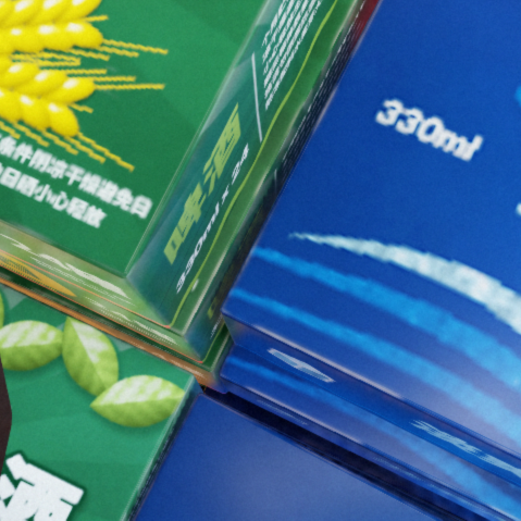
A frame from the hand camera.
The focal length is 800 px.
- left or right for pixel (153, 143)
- Left
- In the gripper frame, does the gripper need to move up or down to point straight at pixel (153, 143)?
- Down
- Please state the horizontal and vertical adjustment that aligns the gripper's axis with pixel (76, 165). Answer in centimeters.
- Left: 7.6 centimeters, then down: 4.4 centimeters
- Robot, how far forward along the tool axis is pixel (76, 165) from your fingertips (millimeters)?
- 182 millimeters
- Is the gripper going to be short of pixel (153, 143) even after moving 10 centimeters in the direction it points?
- Yes
